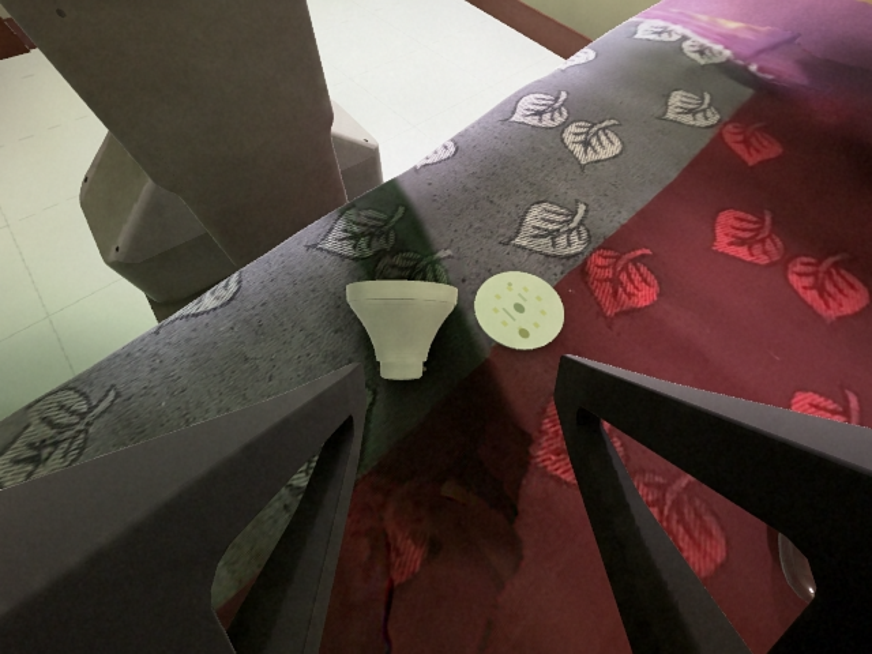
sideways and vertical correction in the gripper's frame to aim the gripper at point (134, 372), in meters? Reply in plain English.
The sideways and vertical offset from the gripper's axis to point (134, 372) is 0.180 m left and 0.055 m down.

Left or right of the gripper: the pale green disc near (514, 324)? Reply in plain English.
Aligning the TCP with the pale green disc near (514, 324) requires a shift to the right.

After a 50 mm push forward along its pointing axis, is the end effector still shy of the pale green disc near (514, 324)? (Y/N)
Y.

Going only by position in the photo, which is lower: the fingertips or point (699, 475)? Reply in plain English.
Point (699, 475) is lower in the photo.

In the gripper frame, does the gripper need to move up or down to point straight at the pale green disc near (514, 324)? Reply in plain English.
To aim directly at the pale green disc near (514, 324), the end effector must shift, in its own frame, down.

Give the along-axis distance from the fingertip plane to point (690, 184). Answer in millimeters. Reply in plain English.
Projected onto the approach axis, the distance from the fingertips to point (690, 184) comes to 215 mm.

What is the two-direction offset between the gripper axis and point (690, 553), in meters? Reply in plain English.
Aligning the claw with point (690, 553) in the gripper frame takes 0.112 m right and 0.111 m down.

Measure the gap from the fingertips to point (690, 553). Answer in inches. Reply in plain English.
From the fingertips, the distance to point (690, 553) comes to 6.3 in.

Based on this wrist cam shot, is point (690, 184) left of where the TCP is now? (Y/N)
N.

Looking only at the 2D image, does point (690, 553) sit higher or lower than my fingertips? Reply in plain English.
Point (690, 553) is lower in the 2D image.

